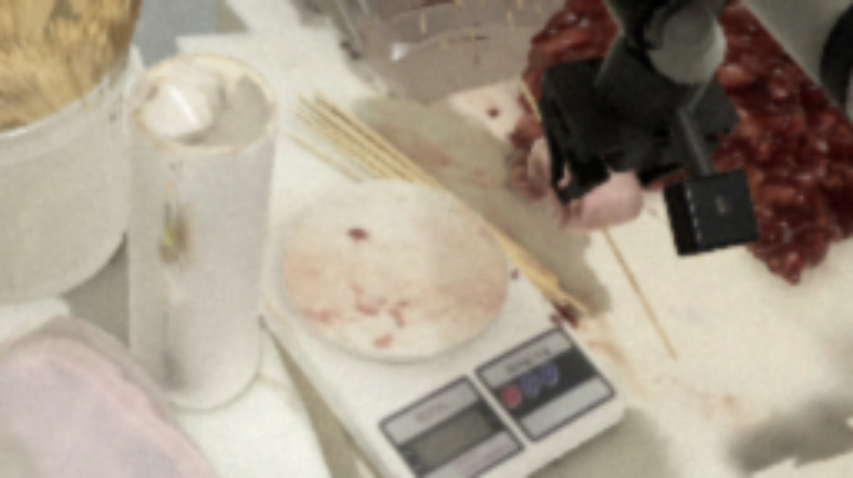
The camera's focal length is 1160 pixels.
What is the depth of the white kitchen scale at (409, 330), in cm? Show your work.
Actual size ≈ 22.5 cm
Edges: (317, 199), (534, 470)
Size in pixels = √((534 - 317)² + (470 - 199)²) = 347 px
Depth = focal length × actual size / size in pixels = 1160 × 22.5 / 347 = 75.2 cm
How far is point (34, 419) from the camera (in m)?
0.64
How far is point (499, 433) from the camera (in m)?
0.69
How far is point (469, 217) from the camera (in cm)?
77.5
